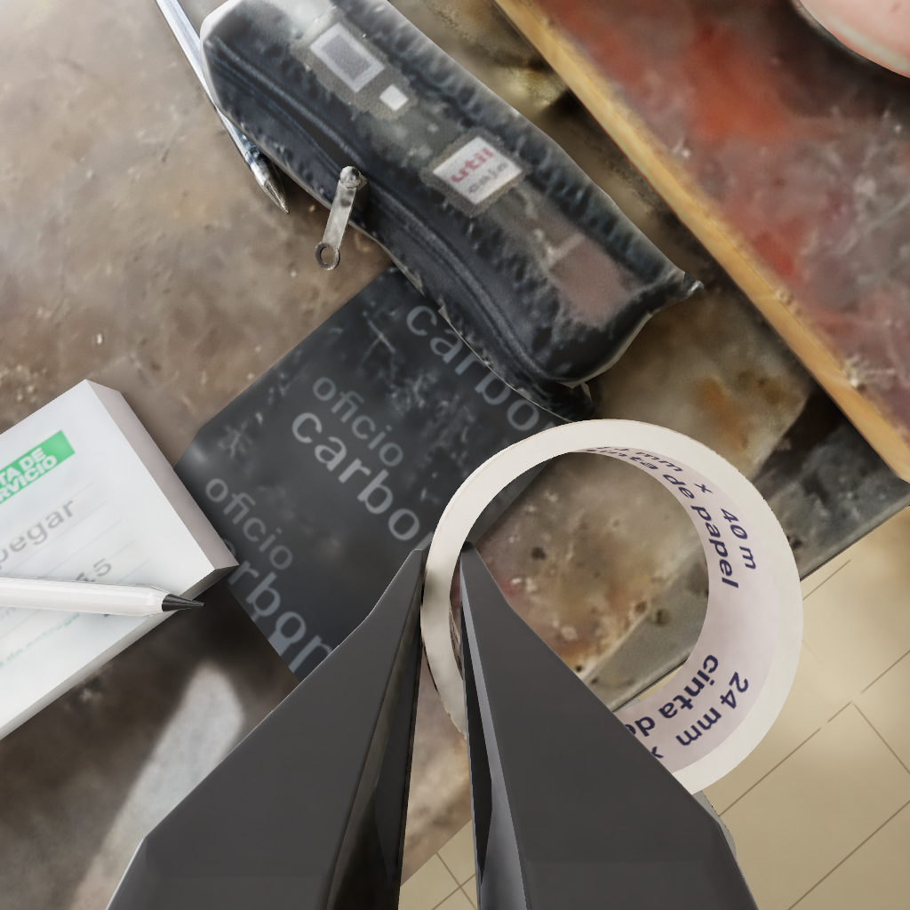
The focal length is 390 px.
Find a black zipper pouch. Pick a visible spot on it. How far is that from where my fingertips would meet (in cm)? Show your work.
Where the fingertips would meet: at (442, 563), depth: about 11.0 cm
Black zipper pouch: at (439, 166), depth: about 13.8 cm
Ahead = object depth - fingertip depth = 13.8 - 11.0 = 2.8 cm
Right of the fingertips: about -0.2 cm
Down from the fingertips: about -13.1 cm
Total distance = sqrt(ahead^2 + right^2 + down^2) = sqrt(2.8^2 + (-0.2)^2 + (-13.1)^2) = 13.4 cm
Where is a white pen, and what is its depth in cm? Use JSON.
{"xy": [132, 598], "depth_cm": 13.5}
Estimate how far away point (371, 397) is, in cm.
16.5
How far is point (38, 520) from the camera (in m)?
0.146
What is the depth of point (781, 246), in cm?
14.2
